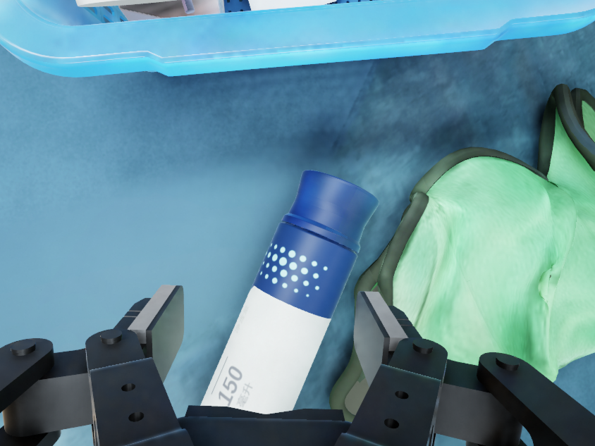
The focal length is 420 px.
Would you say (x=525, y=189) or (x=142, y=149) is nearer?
(x=525, y=189)

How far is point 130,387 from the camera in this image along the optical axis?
3.05 inches

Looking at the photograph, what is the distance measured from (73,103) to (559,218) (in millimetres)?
293

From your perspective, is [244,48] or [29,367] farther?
[244,48]

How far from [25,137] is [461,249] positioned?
0.268 m

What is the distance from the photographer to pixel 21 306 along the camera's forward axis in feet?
0.817

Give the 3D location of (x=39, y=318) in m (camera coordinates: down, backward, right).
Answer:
(0.058, -0.250, -0.158)

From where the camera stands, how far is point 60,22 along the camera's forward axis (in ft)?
0.578

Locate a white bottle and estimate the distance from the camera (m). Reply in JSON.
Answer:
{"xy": [276, 374], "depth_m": 0.214}

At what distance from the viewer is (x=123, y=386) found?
77mm

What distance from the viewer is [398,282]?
0.841 feet

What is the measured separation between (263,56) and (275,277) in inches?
4.35

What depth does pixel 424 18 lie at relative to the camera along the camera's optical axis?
0.164 m

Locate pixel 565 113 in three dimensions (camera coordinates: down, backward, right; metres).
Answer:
(-0.064, -0.251, 0.155)

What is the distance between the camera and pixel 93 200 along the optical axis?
25.5 centimetres

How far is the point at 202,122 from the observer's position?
0.263 m

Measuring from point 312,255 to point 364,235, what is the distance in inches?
2.52

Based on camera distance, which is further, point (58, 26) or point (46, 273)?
point (46, 273)
